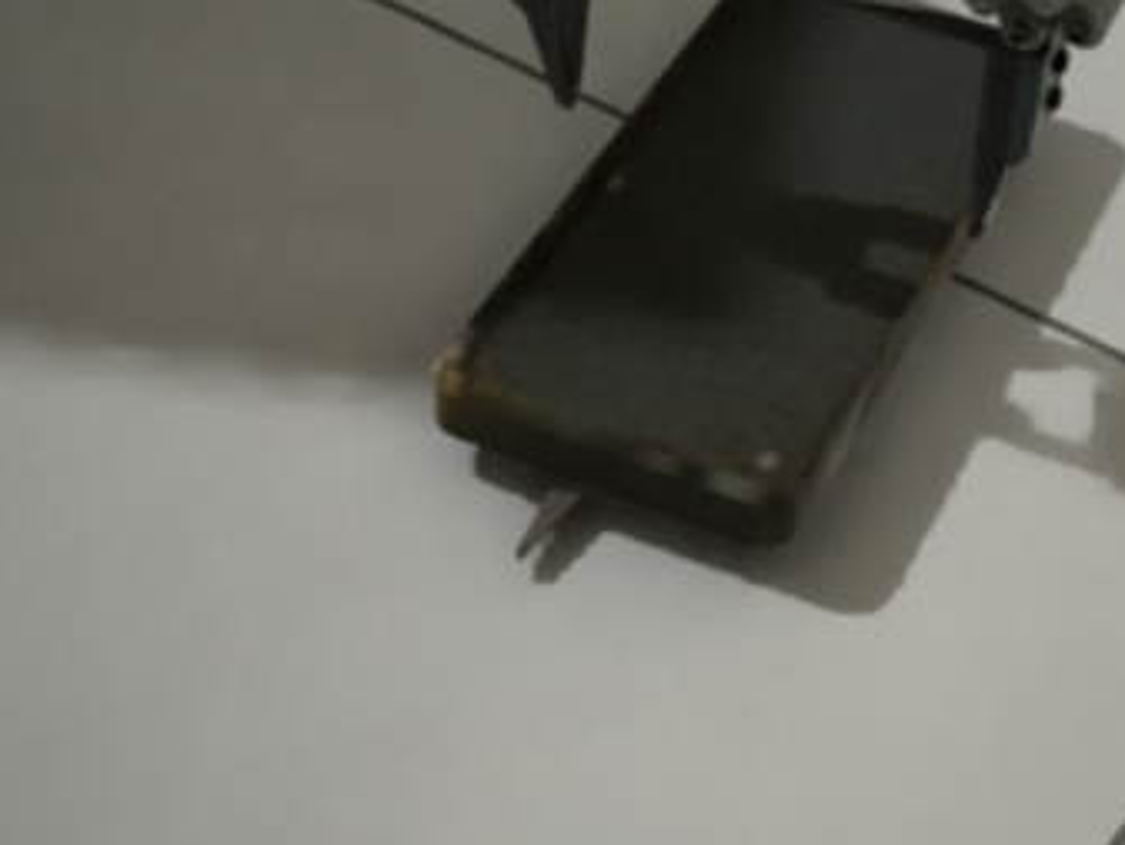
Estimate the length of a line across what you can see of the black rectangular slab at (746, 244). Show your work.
True size ≈ 9.0 cm
Opposite edges: (597, 155), (910, 344)
Apparent size = √((910 - 597)² + (344 - 155)²) = 366 px
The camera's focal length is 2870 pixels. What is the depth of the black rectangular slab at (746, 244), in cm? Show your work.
Depth = focal length · true size / apparent size = 2870 · 9.0 / 366 = 70.6 cm
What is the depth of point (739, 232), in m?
0.663
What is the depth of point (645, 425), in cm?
61.6
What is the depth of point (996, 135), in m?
0.620
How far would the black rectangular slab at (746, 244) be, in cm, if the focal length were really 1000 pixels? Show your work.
Depth = focal length · true size / apparent size = 1000 · 9.0 / 366 = 24.6 cm
